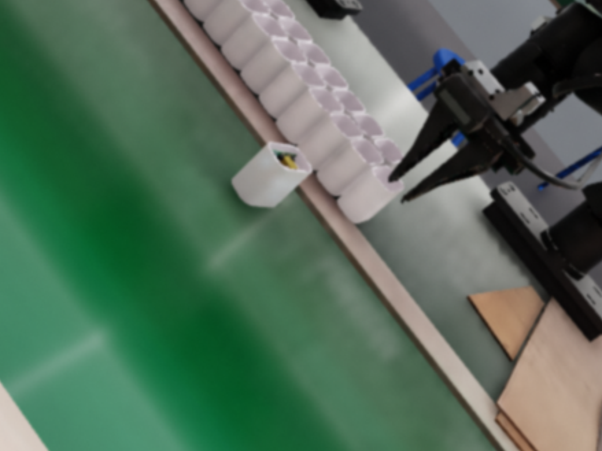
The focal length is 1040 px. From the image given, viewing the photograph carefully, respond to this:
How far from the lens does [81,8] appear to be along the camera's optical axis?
783mm

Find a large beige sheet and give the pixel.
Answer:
(557, 398)

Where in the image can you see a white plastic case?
(351, 202)

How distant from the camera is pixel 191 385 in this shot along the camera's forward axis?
22.70 inches

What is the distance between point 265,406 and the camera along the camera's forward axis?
2.017 ft

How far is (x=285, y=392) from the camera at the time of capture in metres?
0.640

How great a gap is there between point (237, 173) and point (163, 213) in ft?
0.350

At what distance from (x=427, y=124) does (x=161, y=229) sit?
27.4 cm

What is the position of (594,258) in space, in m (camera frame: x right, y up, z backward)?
(0.306, -0.035, -1.089)

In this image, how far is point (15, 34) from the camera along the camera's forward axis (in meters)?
0.691

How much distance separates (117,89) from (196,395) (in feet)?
0.862

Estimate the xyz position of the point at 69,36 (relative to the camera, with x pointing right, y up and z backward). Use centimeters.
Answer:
(-16.3, 13.3, -74.2)

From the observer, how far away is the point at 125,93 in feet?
2.446

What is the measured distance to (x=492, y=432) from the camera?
0.800 m

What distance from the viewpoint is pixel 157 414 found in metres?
0.539

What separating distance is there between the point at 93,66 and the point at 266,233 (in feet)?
0.557
